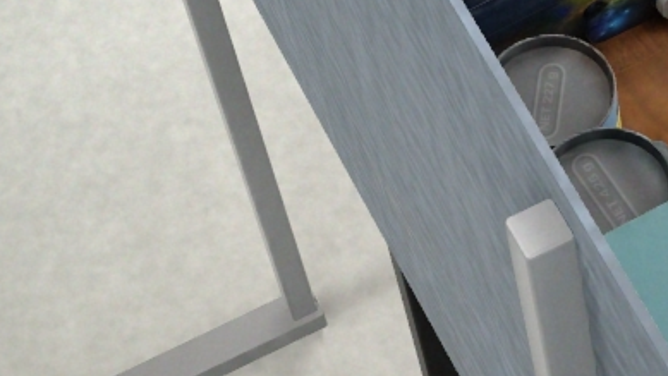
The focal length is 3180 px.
### Tell which is farther away: pixel (x=210, y=4) or pixel (x=23, y=169). Format: JSON
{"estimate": "pixel (x=23, y=169)"}

### Tell which is farther away: pixel (x=495, y=38) or pixel (x=349, y=275). Format: JSON
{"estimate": "pixel (x=349, y=275)"}

### Tell which is farther away: pixel (x=246, y=105) or pixel (x=146, y=145). Format: JSON
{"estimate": "pixel (x=146, y=145)"}

### Estimate the camera's range to pixel (x=318, y=371). Measure in m. Format: JSON
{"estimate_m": 2.33}

